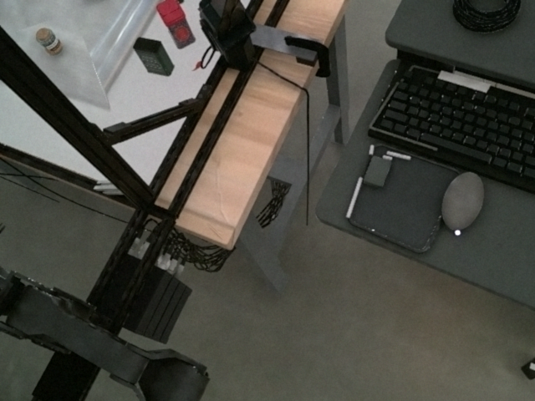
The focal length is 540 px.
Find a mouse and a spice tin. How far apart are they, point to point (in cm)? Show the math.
Mouse: at (454, 210), depth ≈ 82.5 cm
Spice tin: at (151, 59), depth ≈ 110.2 cm
Difference across the image ≈ 60.7 cm
Depth difference = 110.2 − 82.5 = 27.7 cm
Total distance = √(difference across the image² + depth difference²) = √(60.7² + 27.7²) = 66.7 cm
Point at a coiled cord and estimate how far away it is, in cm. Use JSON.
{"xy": [505, 16], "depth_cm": 87.0}
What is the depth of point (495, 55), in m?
0.864
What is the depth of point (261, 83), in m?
1.107
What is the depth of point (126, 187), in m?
0.934
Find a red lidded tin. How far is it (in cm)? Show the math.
Location: (170, 10)
Opposite edges: (167, 27), (185, 18)
Size in the image = √((185 − 167)² + (27 − 18)²) = 20 px
Real size ≈ 4.3 cm
Depth = focal length × real size / size in the image = 540 × 4.3 / 20 = 116.1 cm
